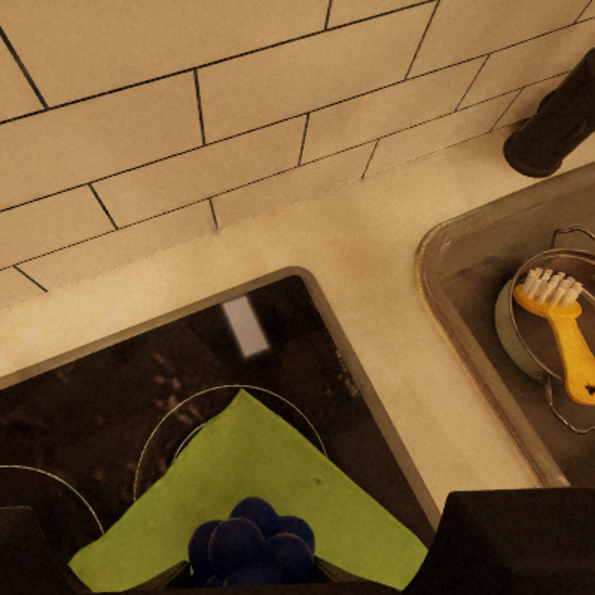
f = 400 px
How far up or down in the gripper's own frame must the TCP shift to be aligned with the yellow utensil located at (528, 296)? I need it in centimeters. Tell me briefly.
It's 5.1 cm up in the gripper's frame.
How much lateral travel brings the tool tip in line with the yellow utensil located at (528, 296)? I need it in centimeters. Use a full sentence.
Measured left/right from the fingertips, the yellow utensil located at (528, 296) sits 19.4 cm right.
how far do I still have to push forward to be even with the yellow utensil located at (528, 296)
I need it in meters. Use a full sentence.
Measured along the approach axis, the fingertips are short of the yellow utensil located at (528, 296) by 0.152 m.
